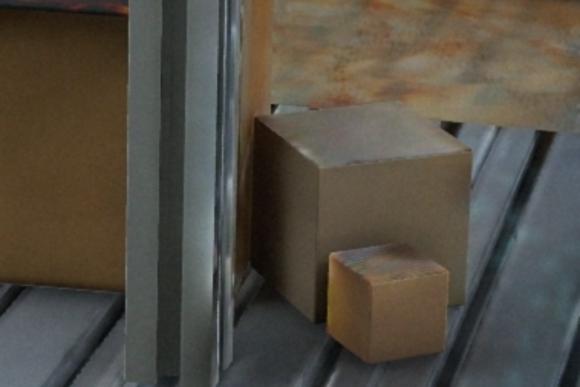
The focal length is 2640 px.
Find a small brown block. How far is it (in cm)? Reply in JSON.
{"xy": [372, 321], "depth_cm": 87.6}
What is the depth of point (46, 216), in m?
0.937
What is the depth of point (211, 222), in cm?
84.5
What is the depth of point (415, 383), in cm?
86.8
